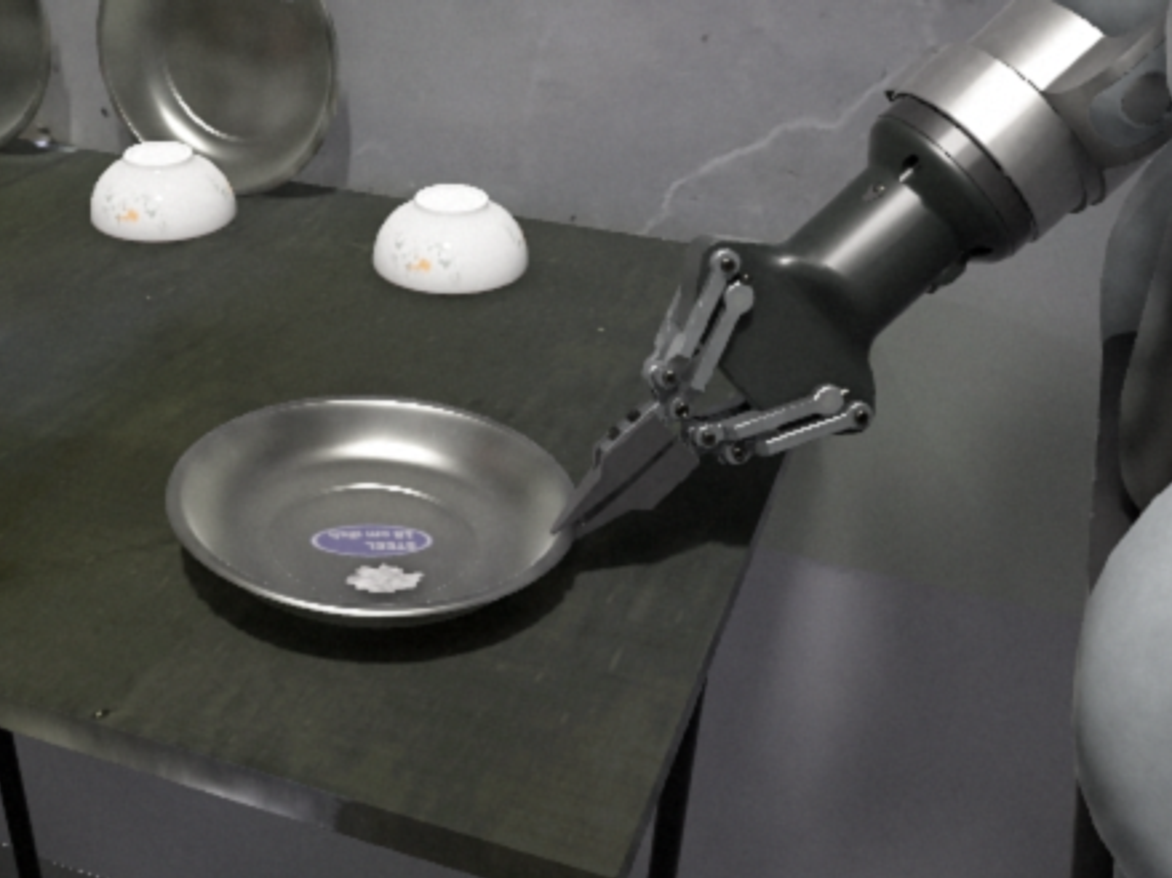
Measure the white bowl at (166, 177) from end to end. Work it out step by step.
Physical size ≈ 8.1 cm
Edges: (93, 192), (231, 192)
Apparent size = 231 − 93 = 138 px
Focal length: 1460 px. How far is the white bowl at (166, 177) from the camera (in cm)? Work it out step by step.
Distance from the camera = focal length × physical size ÷ apparent size = 1460 × 8.1 ÷ 138 = 85.7 cm
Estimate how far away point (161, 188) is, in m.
0.84
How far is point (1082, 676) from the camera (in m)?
0.30
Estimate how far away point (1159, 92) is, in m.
0.47
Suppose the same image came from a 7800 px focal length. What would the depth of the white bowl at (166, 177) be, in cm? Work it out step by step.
Distance from the camera = focal length × physical size ÷ apparent size = 7800 × 8.1 ÷ 138 = 457.8 cm
